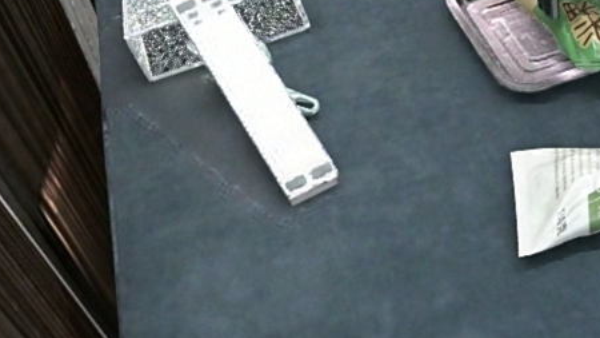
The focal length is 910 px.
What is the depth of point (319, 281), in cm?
82.0
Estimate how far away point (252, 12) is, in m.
1.065
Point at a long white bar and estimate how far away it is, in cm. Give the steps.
Pixel: (246, 66)
Endpoints: (226, 101), (275, 71)
Apparent span = sqrt((275 - 226)^2 + (101 - 71)^2) = 57 px
Actual span: about 6.0 cm
Depth = focal length * actual span / apparent span = 910 * 6.0 / 57 = 95.8 cm
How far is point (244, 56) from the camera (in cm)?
92.7
